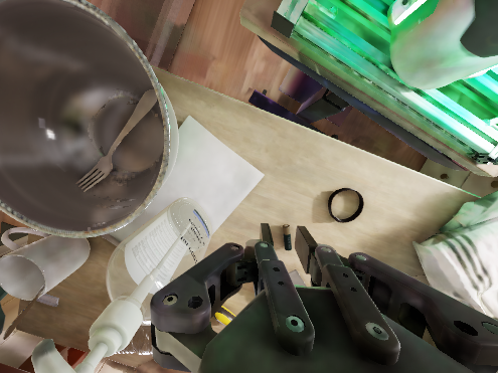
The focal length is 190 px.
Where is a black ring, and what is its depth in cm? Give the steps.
Pixel: (360, 198)
Edges: (328, 205), (364, 205)
Size in the image = 364 - 328 = 36 px
Physical size ≈ 6.5 cm
Distance from the camera = focal length · physical size / size in the image = 190 · 6.5 / 36 = 34.3 cm
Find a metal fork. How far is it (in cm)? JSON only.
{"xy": [107, 162], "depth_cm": 31.2}
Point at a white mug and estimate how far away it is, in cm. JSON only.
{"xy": [50, 269], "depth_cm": 29.4}
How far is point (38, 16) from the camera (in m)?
0.200
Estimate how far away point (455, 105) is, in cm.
33.0
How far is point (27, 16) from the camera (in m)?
0.198
